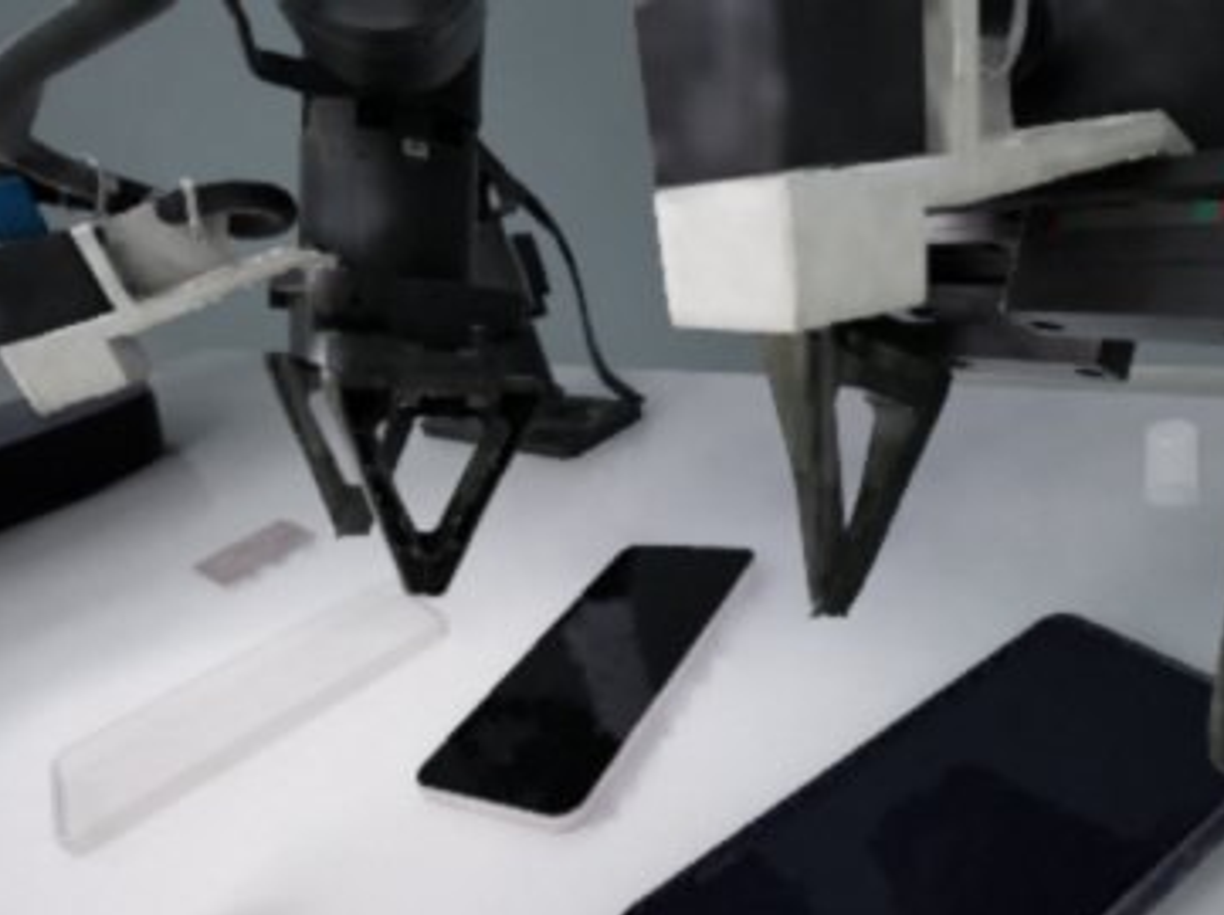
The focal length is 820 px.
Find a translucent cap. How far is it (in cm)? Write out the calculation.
Pixel: (1161, 469)
Opposite edges: (1171, 420), (1171, 504)
Size in the image = 504 - 420 = 84 px
Physical size ≈ 3.2 cm
Distance from the camera = focal length · physical size / size in the image = 820 · 3.2 / 84 = 31.2 cm
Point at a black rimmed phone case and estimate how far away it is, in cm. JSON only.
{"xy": [1164, 872], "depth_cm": 17.8}
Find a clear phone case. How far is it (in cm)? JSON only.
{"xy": [89, 787], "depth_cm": 32.3}
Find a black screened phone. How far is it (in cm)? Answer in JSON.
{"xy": [591, 662], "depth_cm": 30.4}
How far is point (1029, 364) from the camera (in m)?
0.205
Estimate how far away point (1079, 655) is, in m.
0.242
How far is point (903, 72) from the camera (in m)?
0.110
